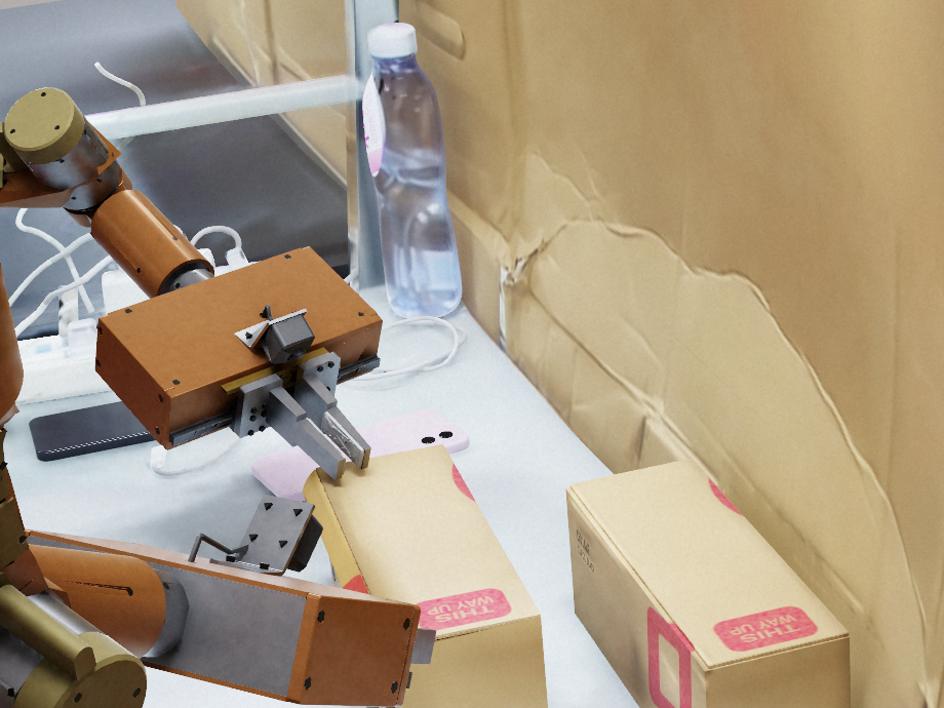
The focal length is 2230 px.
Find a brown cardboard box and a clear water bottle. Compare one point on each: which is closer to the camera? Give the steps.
Brown cardboard box: pixel (659, 629), depth: about 117.7 cm
Clear water bottle: pixel (405, 138), depth: about 170.2 cm
Depths: 117.7 < 170.2
Closer: brown cardboard box
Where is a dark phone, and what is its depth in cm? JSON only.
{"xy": [90, 434], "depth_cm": 160.5}
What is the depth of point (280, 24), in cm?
216.3
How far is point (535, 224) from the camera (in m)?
1.623
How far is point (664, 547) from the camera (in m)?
1.229
